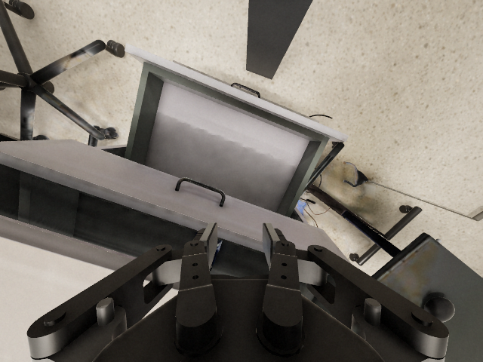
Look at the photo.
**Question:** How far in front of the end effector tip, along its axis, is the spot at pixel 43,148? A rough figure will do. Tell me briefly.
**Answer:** 0.15 metres or so.

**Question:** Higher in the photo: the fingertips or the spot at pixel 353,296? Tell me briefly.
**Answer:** In the photo, the fingertips appear higher than the spot at pixel 353,296.

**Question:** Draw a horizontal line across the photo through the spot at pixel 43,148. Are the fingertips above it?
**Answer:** No.

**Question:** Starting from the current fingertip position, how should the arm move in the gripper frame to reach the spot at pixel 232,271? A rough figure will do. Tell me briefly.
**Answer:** Should be 0.02 metres left, 0.20 metres down and 0.25 metres forward.

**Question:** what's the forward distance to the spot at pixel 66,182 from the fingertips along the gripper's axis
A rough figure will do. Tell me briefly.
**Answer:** 0.11 metres forward.

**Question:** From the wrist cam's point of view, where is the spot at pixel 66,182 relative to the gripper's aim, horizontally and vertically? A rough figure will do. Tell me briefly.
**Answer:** 0.25 metres left and 0.03 metres up should do it.

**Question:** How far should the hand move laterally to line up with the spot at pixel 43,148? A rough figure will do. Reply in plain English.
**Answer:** 0.33 metres left to line up with the spot at pixel 43,148.

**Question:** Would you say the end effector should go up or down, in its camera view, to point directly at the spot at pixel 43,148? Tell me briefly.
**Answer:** Up, in the camera frame.

